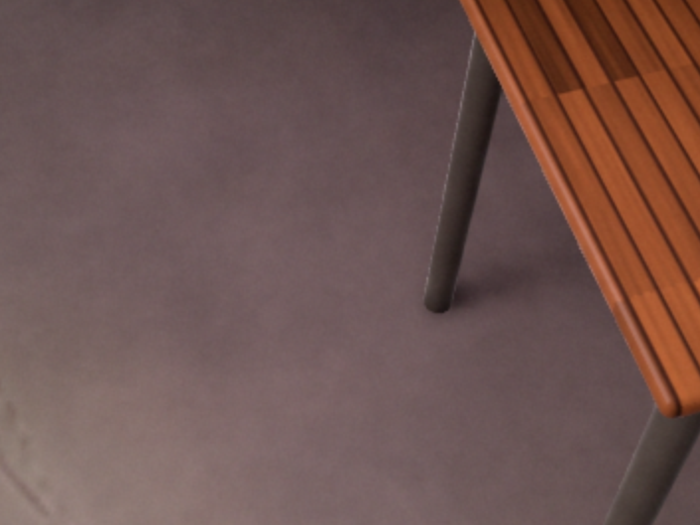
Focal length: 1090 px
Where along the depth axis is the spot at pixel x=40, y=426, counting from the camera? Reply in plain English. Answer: The photo places the spot at pixel x=40, y=426 at a depth of 998 mm.
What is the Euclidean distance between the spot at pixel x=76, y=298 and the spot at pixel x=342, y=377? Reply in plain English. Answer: The direct distance between the spot at pixel x=76, y=298 and the spot at pixel x=342, y=377 works out to 279 mm.
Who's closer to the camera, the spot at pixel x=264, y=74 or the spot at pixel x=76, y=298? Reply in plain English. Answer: Between the spot at pixel x=264, y=74 and the spot at pixel x=76, y=298, the one closer to the camera is the spot at pixel x=76, y=298.
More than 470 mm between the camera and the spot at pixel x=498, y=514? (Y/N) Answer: Y
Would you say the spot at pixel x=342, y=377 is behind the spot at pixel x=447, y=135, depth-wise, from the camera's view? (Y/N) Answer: N
